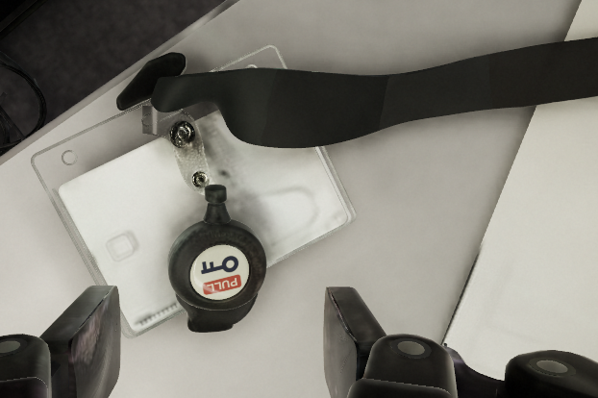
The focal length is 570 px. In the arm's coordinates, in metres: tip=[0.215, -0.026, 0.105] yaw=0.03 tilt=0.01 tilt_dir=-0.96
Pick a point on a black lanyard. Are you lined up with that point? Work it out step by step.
Black lanyard: pixel (294, 121)
Going straight down, the gripper lands at: (222, 278)
Offset right in the picture ~ 0.022 m
Offset up in the picture ~ 0.048 m
Picture right, in the arm's axes = (cos(yaw), sin(yaw)) = (cos(0.03), sin(0.03)) = (1.000, 0.030)
Picture up, in the arm's axes = (-sin(yaw), cos(yaw)) = (-0.030, 1.000)
Move = offset right * picture right + offset up * picture up = 0.022 * (1.000, 0.030) + 0.048 * (-0.030, 1.000) = (0.021, 0.049) m
New position = tip + move = (0.215, -0.026) + (0.021, 0.049) = (0.236, 0.023) m
Distance to move = sqrt(0.021**2 + 0.049**2) = 0.053 m
Lined up (within 0.02 m)? 0.053 >= 0.02, so no
